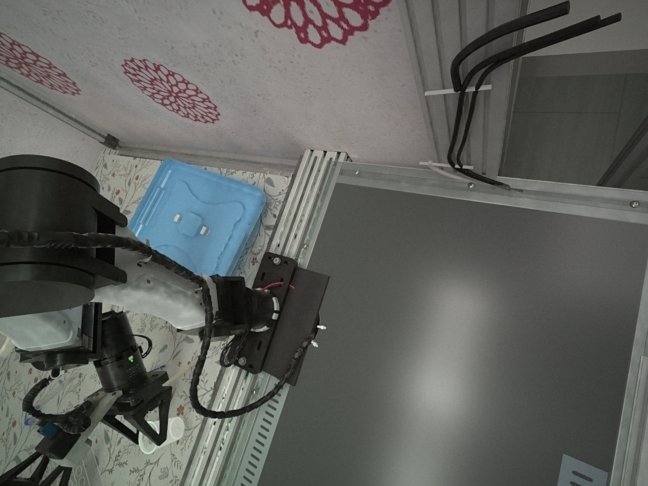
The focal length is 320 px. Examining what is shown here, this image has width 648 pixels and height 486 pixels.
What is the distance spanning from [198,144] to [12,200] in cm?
66.0

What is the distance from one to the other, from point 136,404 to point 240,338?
164 mm

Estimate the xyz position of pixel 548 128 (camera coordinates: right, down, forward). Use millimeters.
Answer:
(831, -424, 1184)

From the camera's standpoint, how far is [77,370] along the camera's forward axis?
0.726 m

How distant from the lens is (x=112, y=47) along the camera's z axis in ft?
1.652

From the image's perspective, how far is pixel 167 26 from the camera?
413 mm

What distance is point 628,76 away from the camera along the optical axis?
1126mm

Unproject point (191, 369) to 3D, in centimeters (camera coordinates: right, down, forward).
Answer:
(-24.7, 23.6, 59.6)

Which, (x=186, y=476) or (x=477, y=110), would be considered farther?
(x=186, y=476)

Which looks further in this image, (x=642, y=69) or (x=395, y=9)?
(x=642, y=69)

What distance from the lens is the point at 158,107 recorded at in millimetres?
668

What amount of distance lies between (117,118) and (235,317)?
670mm

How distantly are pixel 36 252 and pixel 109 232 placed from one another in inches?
2.77

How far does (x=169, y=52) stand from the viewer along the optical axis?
1.534ft

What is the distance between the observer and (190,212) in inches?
27.18

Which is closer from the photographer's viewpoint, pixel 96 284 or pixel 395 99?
pixel 96 284

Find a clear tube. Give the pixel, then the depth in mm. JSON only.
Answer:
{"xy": [67, 382], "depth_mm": 711}

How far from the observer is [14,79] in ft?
2.546
